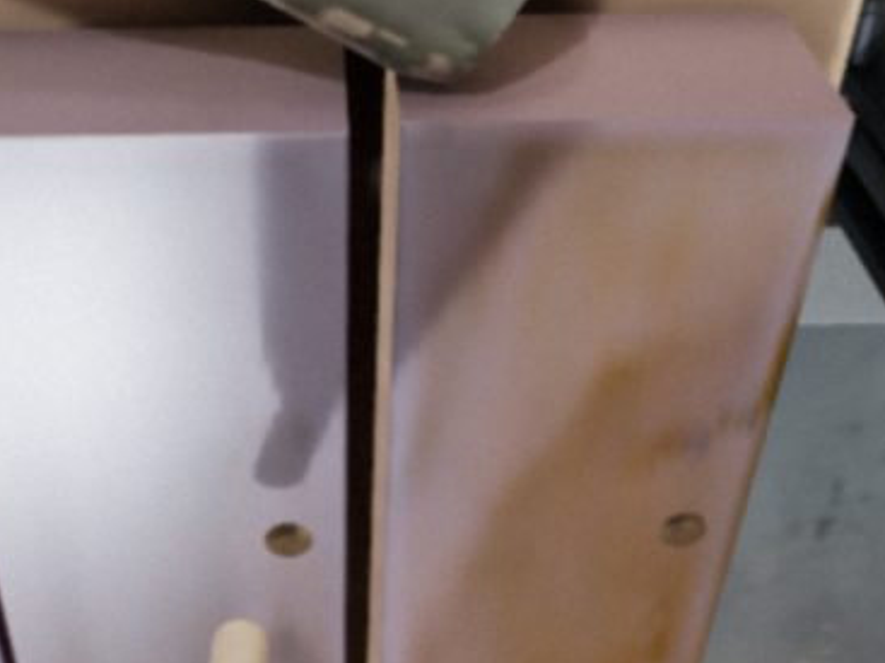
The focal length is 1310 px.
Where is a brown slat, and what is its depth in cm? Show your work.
Position in the image: (616, 343)
Opposite edges: (374, 466), (752, 478)
Span in pixels = √((752 - 374)² + (478 - 466)²) = 378 px
Real span ≈ 4.0 cm
Distance from the camera = focal length × real span / span in pixels = 1310 × 4.0 / 378 = 13.9 cm
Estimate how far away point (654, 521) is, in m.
0.14
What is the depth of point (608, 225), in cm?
11.9
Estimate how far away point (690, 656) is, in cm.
15.8
